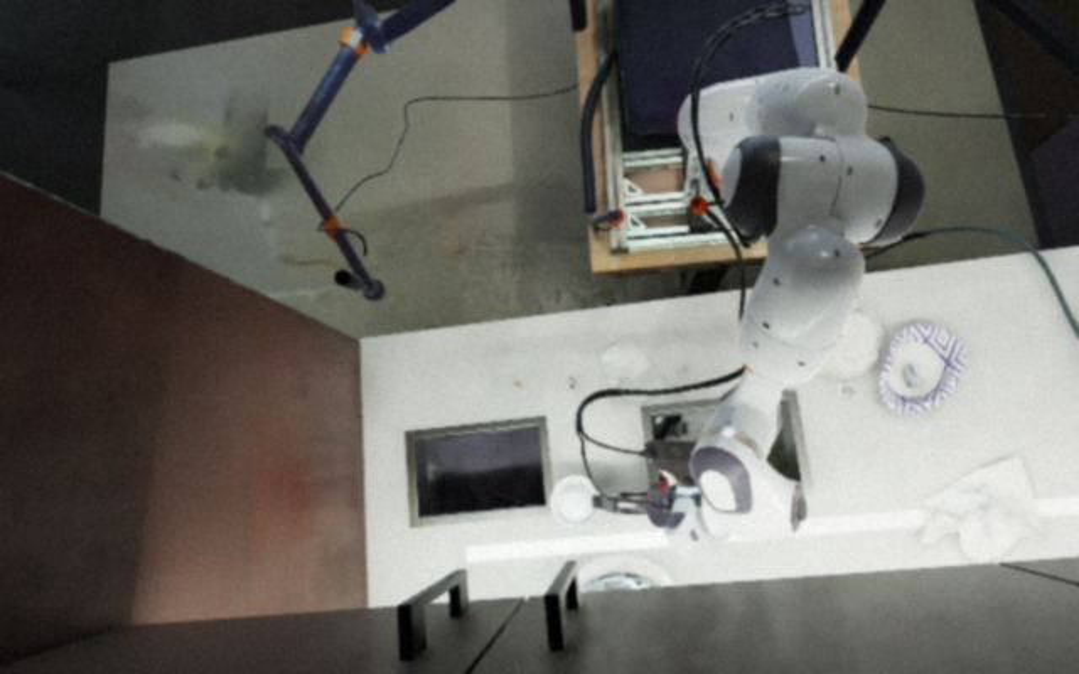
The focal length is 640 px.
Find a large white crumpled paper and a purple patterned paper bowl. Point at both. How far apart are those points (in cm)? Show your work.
Large white crumpled paper: at (992, 499), depth ≈ 110.7 cm
Purple patterned paper bowl: at (936, 349), depth ≈ 116.6 cm
Offset across the image ≈ 26.6 cm
Depth offset = 116.6 - 110.7 = 5.9 cm
Distance = √(offset across the image² + depth offset²) = √(26.6² + 5.9²) = 27.2 cm
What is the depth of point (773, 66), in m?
1.25
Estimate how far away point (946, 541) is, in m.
1.11
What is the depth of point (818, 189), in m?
0.68
